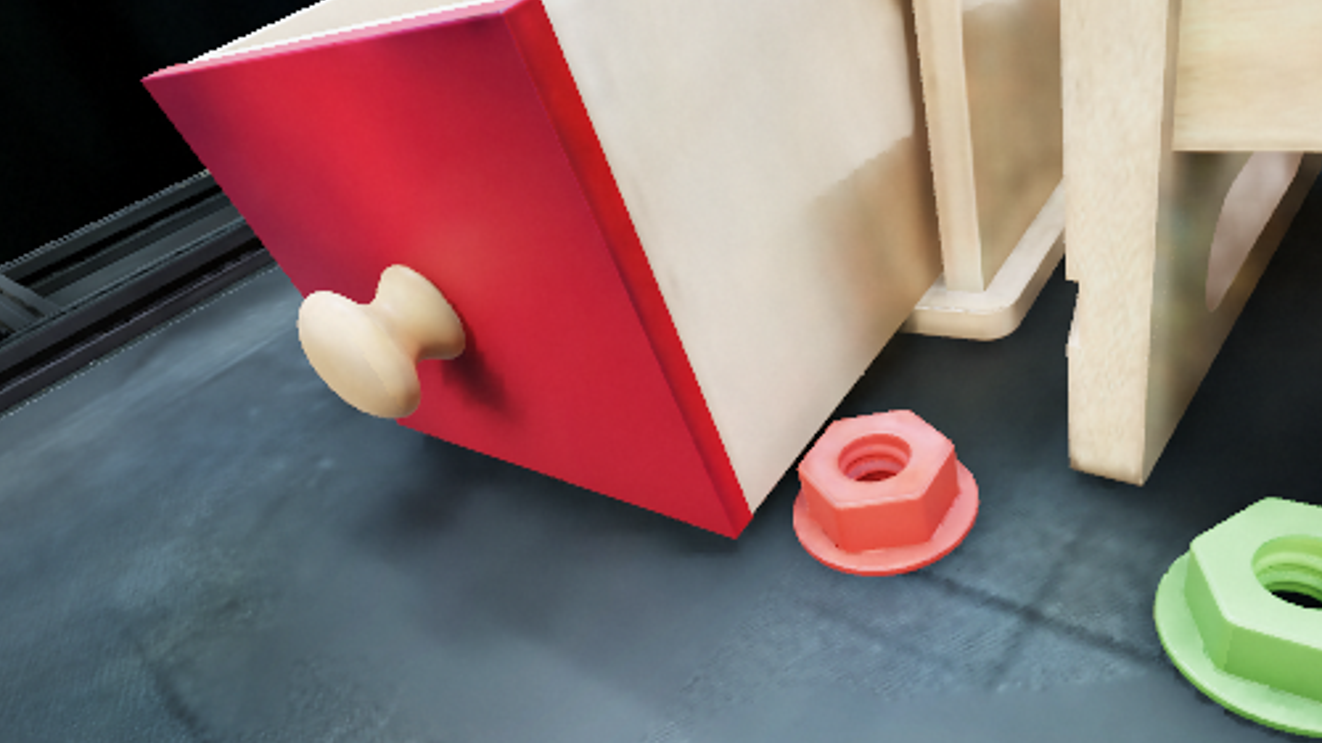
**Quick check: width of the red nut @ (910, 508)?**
3.4 cm

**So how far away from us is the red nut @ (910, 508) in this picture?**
13.2 cm

